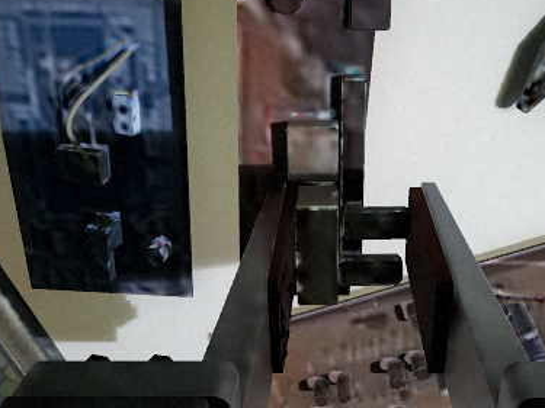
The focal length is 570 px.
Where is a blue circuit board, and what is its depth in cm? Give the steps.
Position in the image: (115, 147)
Endpoints: (4, 146), (187, 139)
Span in pixels = √((187 - 4)² + (146 - 139)²) = 183 px
Physical span ≈ 5.5 cm
Depth = focal length · physical span / span in pixels = 570 · 5.5 / 183 = 17.1 cm
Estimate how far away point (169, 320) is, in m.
0.206
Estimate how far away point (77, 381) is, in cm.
6.8
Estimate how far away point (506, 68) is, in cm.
16.6
